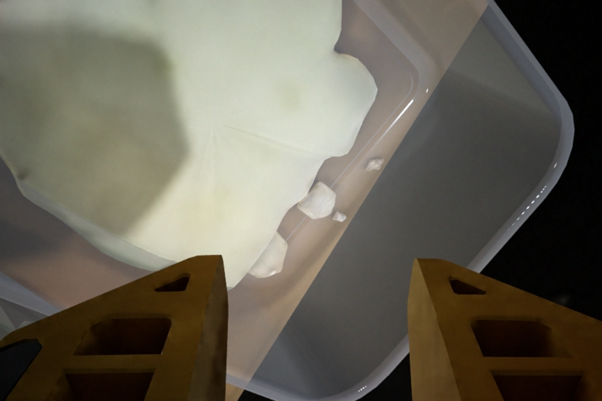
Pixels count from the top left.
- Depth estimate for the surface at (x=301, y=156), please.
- Roughly 22.3cm.
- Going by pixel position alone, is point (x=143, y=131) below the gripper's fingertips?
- No.
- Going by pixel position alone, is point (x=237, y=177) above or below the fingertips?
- Above.
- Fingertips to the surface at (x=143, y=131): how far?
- Roughly 9.6cm.
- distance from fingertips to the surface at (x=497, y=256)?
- Roughly 13.2cm.
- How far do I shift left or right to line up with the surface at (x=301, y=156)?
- Left 0.4cm.
